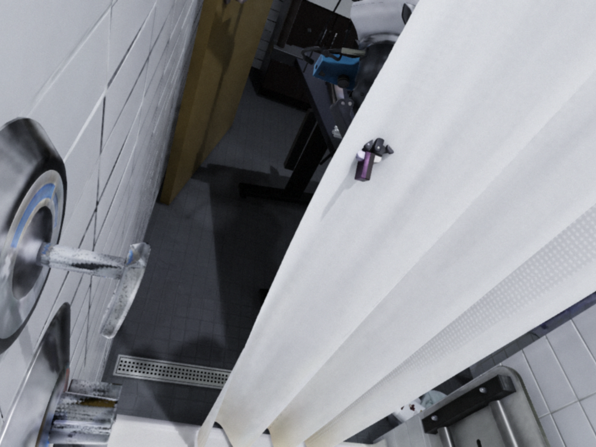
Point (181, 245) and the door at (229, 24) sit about three feet from each other.
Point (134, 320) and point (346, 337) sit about three feet from each other.
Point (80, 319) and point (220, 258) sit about four feet from each other.
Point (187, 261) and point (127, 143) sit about four feet from each other.
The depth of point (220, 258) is six feet.
